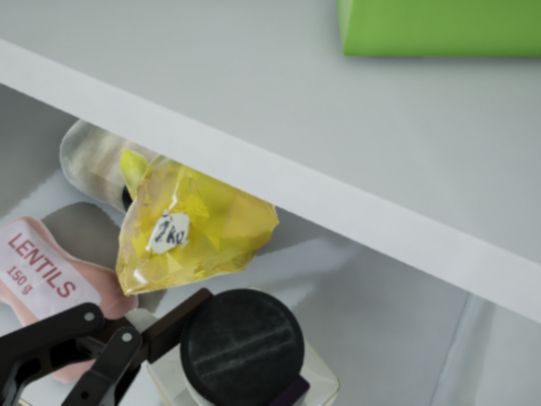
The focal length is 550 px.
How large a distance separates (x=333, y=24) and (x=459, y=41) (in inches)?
1.17

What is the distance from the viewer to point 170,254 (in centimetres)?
36.9

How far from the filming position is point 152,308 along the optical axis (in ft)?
1.395

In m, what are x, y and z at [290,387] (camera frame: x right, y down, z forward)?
(0.008, 0.076, 0.228)

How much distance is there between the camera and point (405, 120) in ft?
0.389

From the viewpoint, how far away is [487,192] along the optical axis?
10.9cm

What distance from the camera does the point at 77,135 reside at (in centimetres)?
45.9

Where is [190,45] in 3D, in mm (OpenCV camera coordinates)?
(-19, -37, 130)

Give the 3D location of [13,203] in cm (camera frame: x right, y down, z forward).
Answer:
(-22.4, 0.0, 47.5)

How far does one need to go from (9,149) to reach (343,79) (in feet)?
1.520

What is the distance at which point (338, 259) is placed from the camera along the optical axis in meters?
0.455

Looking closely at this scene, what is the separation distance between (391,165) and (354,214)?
12 mm

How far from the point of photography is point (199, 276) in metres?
0.375

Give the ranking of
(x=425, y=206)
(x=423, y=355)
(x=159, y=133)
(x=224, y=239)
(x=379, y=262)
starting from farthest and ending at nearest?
(x=379, y=262) → (x=423, y=355) → (x=224, y=239) → (x=159, y=133) → (x=425, y=206)

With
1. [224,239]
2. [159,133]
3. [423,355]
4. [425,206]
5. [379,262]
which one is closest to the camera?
[425,206]

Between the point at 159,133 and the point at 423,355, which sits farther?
the point at 423,355

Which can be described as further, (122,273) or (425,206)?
(122,273)

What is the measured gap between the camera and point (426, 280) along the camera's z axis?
0.447 metres

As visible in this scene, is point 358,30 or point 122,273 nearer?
point 358,30

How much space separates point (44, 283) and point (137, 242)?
0.076 meters

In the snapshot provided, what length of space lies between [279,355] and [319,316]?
193 millimetres

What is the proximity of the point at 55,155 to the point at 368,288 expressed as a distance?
30.6cm

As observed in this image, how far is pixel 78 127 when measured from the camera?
18.42 inches
